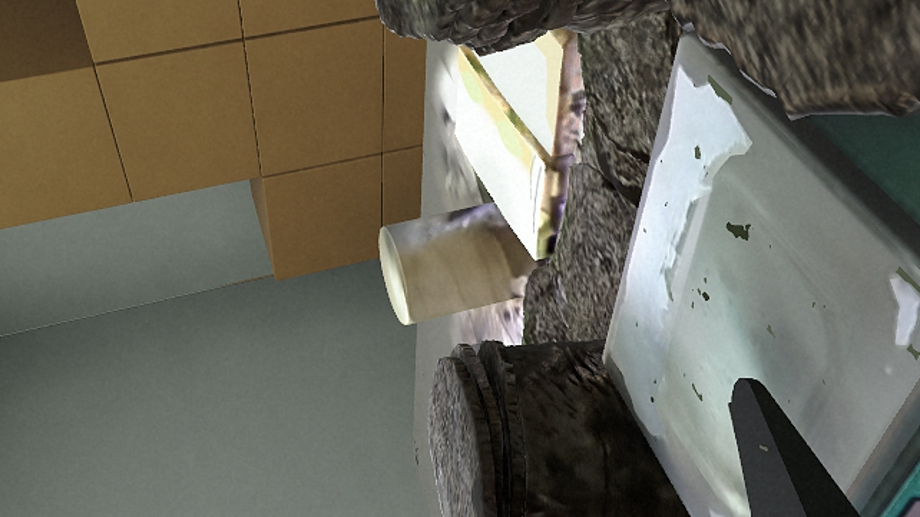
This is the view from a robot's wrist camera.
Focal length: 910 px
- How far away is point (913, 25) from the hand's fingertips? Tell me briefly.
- Roughly 8.4 centimetres.
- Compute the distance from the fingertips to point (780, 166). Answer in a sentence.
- I'd put it at 41.3 centimetres.
